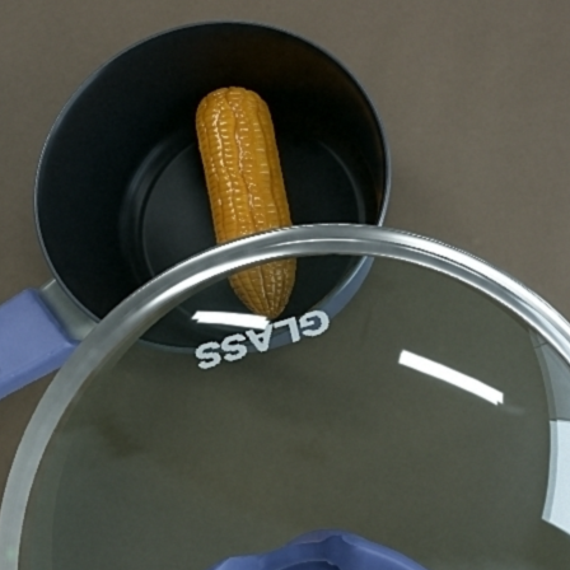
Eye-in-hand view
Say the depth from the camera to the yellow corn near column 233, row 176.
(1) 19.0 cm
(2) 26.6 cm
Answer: 2
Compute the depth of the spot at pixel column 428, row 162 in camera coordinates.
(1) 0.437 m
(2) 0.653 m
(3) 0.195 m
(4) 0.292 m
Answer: 4
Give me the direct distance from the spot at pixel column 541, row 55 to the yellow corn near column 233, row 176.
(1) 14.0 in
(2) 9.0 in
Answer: 2
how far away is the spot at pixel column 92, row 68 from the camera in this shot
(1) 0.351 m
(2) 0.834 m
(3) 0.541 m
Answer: 1
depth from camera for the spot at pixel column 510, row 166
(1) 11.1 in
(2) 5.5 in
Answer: 1
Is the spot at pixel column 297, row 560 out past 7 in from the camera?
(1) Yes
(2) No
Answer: 2
